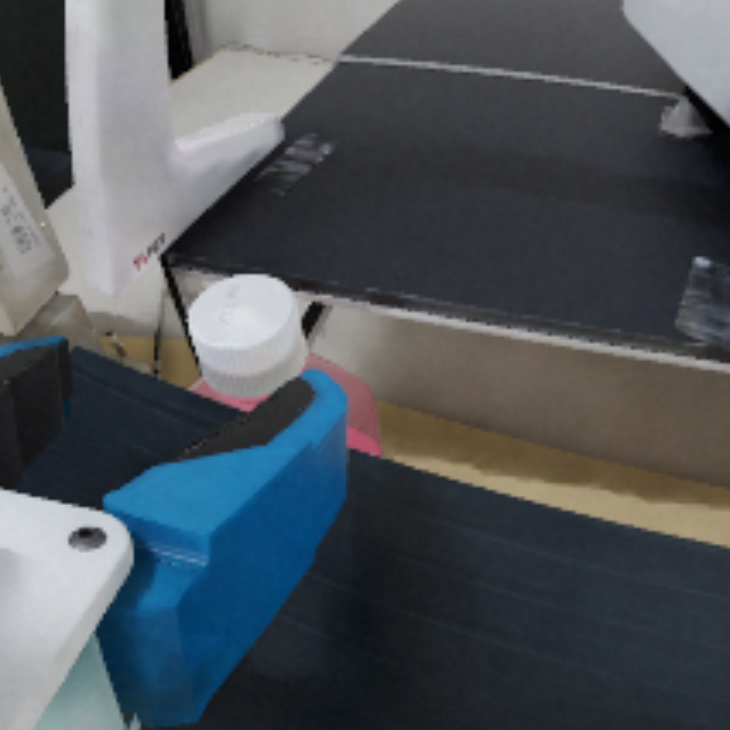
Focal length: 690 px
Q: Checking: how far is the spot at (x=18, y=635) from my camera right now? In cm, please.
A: 7.9
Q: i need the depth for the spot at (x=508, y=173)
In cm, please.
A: 34.2
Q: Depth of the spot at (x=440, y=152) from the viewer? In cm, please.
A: 36.2
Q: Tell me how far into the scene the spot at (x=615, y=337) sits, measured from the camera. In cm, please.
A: 25.7
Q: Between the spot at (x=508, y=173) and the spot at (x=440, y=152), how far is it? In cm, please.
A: 4.3
